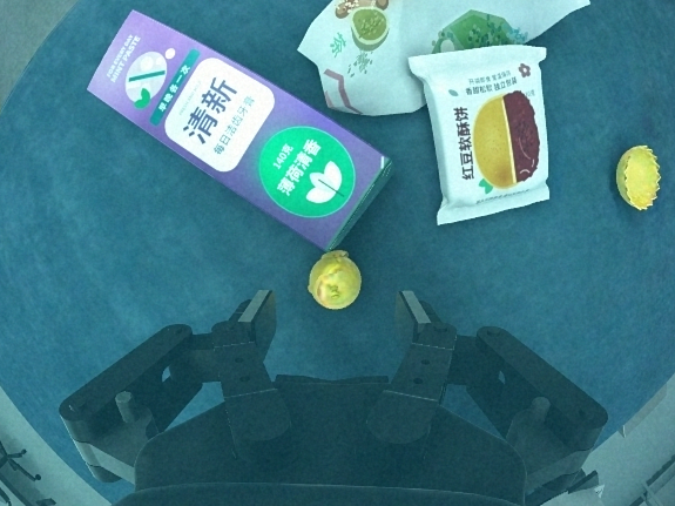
> How broad is the small yellow lumpy toy? Roughly is fine. Say it as you would aloud.
One inch
> From the yellow scalloped cup @ column 633, row 166, how far is the small yellow lumpy toy @ column 337, row 284? Roughly is fine. Say it as you would aloud.
Ten inches
> How far does the camera sit from the small white snack bag @ column 503, row 143? Roughly is fine. Say it as you would aloud.
Six inches
